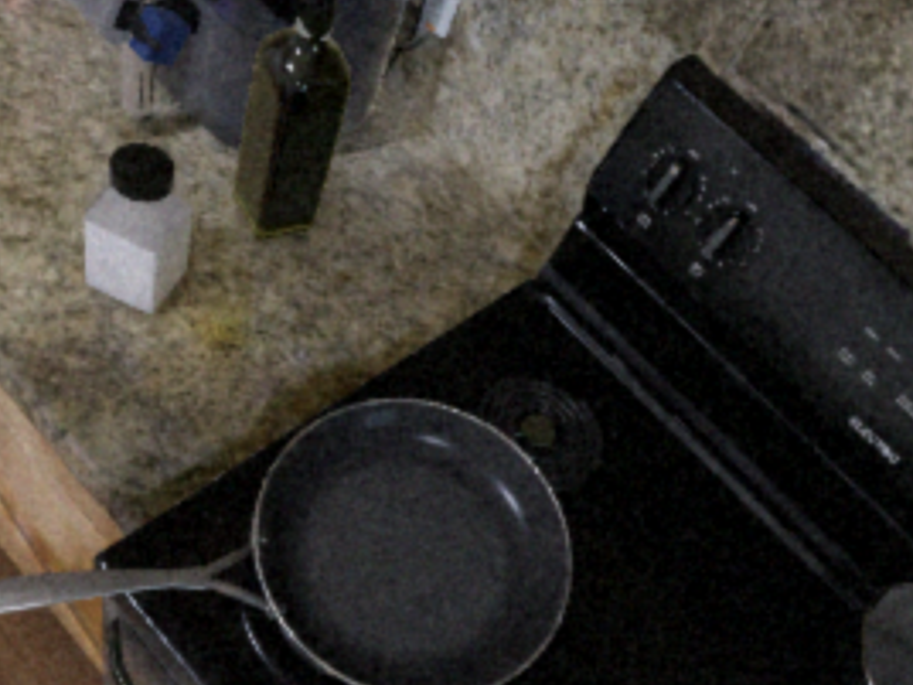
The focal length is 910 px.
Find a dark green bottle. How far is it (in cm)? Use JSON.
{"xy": [308, 69], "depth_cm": 84.6}
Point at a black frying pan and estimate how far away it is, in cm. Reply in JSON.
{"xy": [396, 604], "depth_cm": 77.7}
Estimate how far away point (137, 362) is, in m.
0.89
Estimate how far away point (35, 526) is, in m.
1.25
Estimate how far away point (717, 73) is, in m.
0.90
